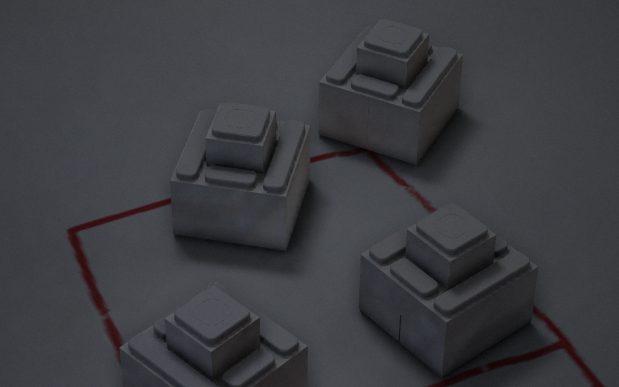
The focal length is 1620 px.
depth at the white block at 459,291	398 mm
closest between point 10,115 and point 424,263	point 424,263
camera range to point 14,333	416 mm
distance from camera to point 156,252	440 mm
point 90,247 camera range	442 mm
point 10,115 → the white block at 459,291 length	162 mm
point 565,212 distance from viewpoint	455 mm
